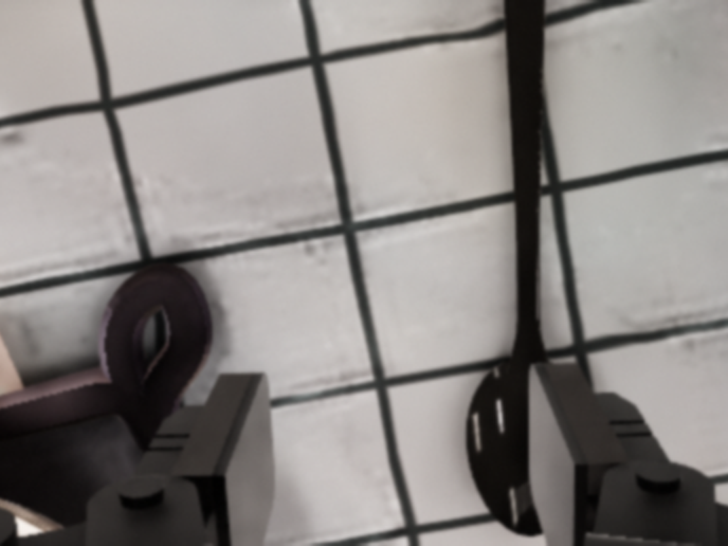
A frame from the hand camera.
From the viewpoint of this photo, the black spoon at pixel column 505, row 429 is 24.1 centimetres away.
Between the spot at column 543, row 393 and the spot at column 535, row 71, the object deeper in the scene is the spot at column 535, row 71.
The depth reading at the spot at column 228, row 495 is 12.3 centimetres.
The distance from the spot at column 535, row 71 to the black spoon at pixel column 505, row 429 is 8.3 centimetres.
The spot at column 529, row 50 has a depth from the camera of 22.4 centimetres.
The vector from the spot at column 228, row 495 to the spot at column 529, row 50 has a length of 13.7 centimetres.
